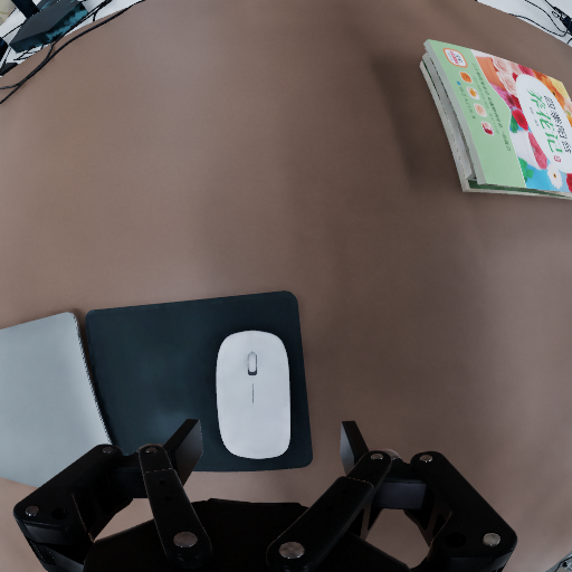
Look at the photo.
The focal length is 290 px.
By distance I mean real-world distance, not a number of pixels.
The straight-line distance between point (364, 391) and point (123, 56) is 48.0 cm.
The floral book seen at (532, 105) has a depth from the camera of 20.1 cm.
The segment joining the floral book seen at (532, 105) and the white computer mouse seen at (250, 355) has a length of 40.3 cm.
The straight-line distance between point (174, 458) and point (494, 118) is 35.6 cm.
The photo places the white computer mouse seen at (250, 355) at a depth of 21.5 cm.
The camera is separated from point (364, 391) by 23.8 cm.
